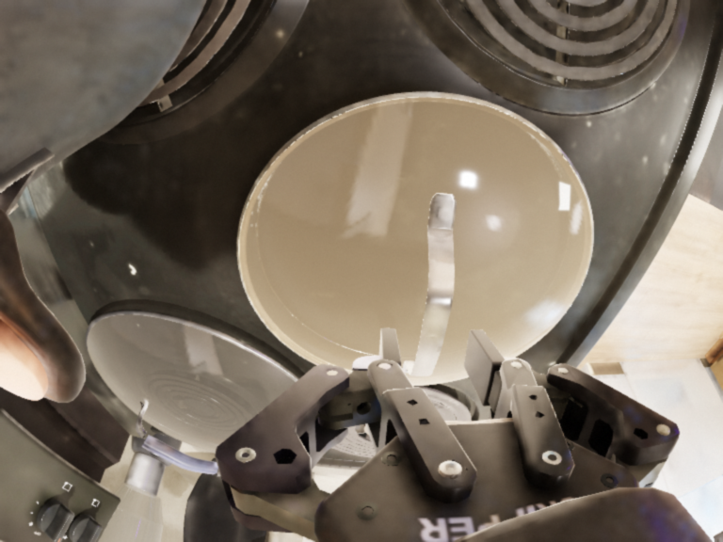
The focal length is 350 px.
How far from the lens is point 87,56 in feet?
0.22

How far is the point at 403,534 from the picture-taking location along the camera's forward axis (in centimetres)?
5.4

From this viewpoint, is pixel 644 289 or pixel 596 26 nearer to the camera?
pixel 596 26

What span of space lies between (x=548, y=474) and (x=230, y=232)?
0.730 ft

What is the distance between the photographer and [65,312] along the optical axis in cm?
28.4

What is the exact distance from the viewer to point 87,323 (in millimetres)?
308

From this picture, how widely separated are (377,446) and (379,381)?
0.02 metres

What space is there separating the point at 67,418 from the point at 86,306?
0.19 meters

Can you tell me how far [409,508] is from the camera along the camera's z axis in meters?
0.06

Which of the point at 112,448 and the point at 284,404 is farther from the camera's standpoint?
the point at 112,448

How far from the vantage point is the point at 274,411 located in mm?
91

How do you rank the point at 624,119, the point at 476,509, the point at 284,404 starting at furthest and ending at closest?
the point at 624,119, the point at 284,404, the point at 476,509

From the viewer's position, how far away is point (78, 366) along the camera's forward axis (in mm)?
70

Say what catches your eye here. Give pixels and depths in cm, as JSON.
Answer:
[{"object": "glass lid", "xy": [153, 363], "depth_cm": 27.4}]

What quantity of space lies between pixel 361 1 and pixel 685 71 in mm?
208

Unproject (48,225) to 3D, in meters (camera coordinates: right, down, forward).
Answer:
(-0.286, -0.042, 0.224)

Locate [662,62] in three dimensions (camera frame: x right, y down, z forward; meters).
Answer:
(0.180, -0.125, 0.124)

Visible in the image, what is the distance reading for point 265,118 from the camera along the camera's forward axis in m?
0.17
